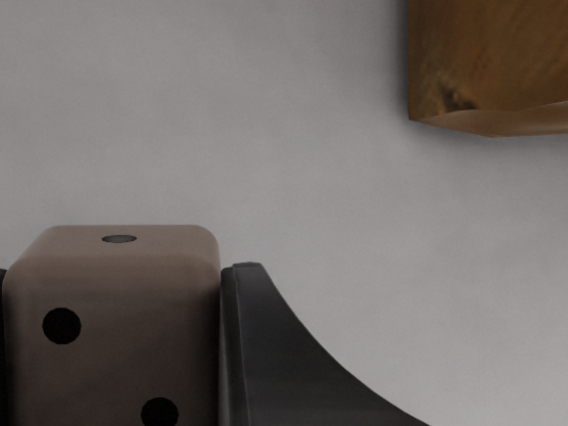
Prompt: Estimate, in the real 3D scene, the distance from the spot at pixel 458,203 to the die seen at 76,364. Report lengths in cm. A rough figure will do. Leave out the unit.
Response: 18

Prompt: is the spot at pixel 291,423 more distant from the lens than the die seen at 76,364
Return a boolean.
Response: false

Prompt: how far apart the spot at pixel 296,27 and the spot at pixel 76,211
Report lengths in cm. A rough figure will do. Leave out the unit.
Response: 8

Prompt: Range to the spot at pixel 458,203? Report lengths in cm. A rough figure will do. Leave out the unit.
Response: 28

Prompt: dist the spot at pixel 328,338 to the spot at pixel 562,283? Report lengths in cm. A rough figure will do. Leave out the unit.
Response: 8

Prompt: What distance is the spot at pixel 365,423 from the camera at? Report lengths in cm. A rough figure will do. Leave out the unit.
Response: 8

Prompt: Depth to the spot at pixel 296,27, please. Report lengths in cm. A rough figure will do. Leave out the unit.
Response: 26

Prompt: Distance of the spot at pixel 328,338 from the lens? Report lengths in cm. A rough figure will do. Leave out the unit.
Response: 26

